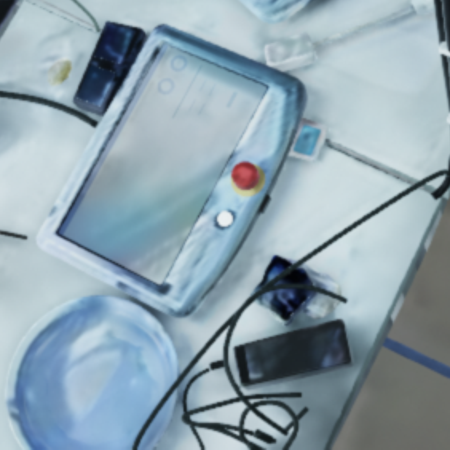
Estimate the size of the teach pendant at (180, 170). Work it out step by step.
Actual size ~ 30.2 cm
Endpoints: (115, 287), (244, 56)
Size in the image = sqrt((244 - 115)**2 + (287 - 56)**2) = 265 px
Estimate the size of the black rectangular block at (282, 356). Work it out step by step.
Actual size ~ 12.2 cm
Endpoints: (236, 367), (349, 342)
Size in the image = sqrt((349 - 236)**2 + (367 - 342)**2) = 116 px
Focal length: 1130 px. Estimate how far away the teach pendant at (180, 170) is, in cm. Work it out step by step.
Depth = focal length * actual size / size in the image = 1130 * 30.2 / 265 = 128.8 cm
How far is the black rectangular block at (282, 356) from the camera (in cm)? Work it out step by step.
Depth = focal length * actual size / size in the image = 1130 * 12.2 / 116 = 118.8 cm
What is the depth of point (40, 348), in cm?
126.0
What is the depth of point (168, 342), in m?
1.21
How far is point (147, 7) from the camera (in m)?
1.40
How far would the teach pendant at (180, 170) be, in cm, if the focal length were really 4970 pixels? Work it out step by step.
Depth = focal length * actual size / size in the image = 4970 * 30.2 / 265 = 566.4 cm
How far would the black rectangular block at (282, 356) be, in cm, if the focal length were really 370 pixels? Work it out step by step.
Depth = focal length * actual size / size in the image = 370 * 12.2 / 116 = 38.9 cm
